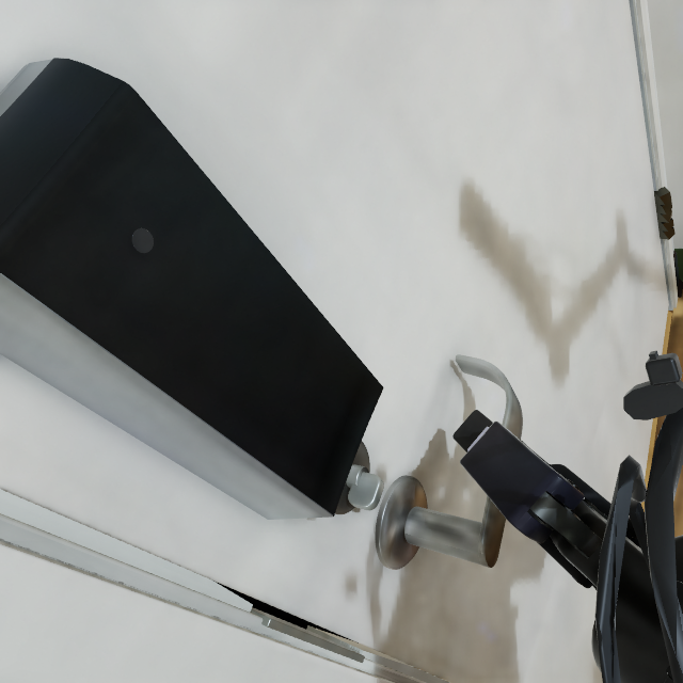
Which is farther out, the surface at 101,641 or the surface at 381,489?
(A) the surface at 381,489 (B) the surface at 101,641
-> (A) the surface at 381,489
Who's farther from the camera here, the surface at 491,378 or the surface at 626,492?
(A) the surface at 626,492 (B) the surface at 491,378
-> (B) the surface at 491,378
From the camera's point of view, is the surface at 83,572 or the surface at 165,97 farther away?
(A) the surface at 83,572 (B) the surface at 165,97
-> (B) the surface at 165,97
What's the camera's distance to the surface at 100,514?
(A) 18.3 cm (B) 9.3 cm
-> (A) 18.3 cm
